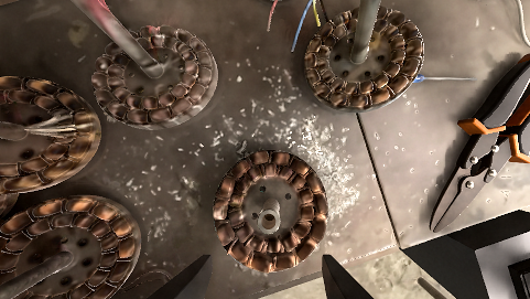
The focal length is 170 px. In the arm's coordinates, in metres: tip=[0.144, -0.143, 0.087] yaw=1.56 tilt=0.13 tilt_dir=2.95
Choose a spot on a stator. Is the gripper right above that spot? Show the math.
Stator: at (147, 65)
Going straight down, the gripper lands at: (270, 230)
Gap right in the image: about -0.137 m
Gap up in the image: about 0.146 m
Image right, in the arm's axes = (cos(yaw), sin(yaw)) = (cos(1.56), sin(1.56)) = (0.011, 1.000)
Image up, in the arm's axes = (-sin(yaw), cos(yaw)) = (-1.000, 0.011)
Move = gap right * image right + gap up * image up = -0.137 * (0.011, 1.000) + 0.146 * (-1.000, 0.011) = (-0.148, -0.135) m
Goal = tip + move = (0.144, -0.143) + (-0.148, -0.135) = (-0.004, -0.278) m
Length of the move = sqrt((-0.148)^2 + (-0.135)^2) = 0.200 m
Lined up (within 0.02 m)? 0.200 >= 0.02, so no
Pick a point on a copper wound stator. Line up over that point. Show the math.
Copper wound stator: at (246, 196)
Going straight down, the gripper lands at: (270, 230)
Gap right in the image: about -0.033 m
Gap up in the image: about -0.002 m
Image right, in the arm's axes = (cos(yaw), sin(yaw)) = (cos(1.56), sin(1.56)) = (0.011, 1.000)
Image up, in the arm's axes = (-sin(yaw), cos(yaw)) = (-1.000, 0.011)
Move = gap right * image right + gap up * image up = -0.033 * (0.011, 1.000) + (-0.002) * (-1.000, 0.011) = (0.002, -0.033) m
Goal = tip + move = (0.144, -0.143) + (0.002, -0.033) = (0.146, -0.176) m
Length of the move = sqrt(0.002^2 + (-0.033)^2) = 0.033 m
Lined up to begin with (within 0.02 m)? 0.033 >= 0.02, so no
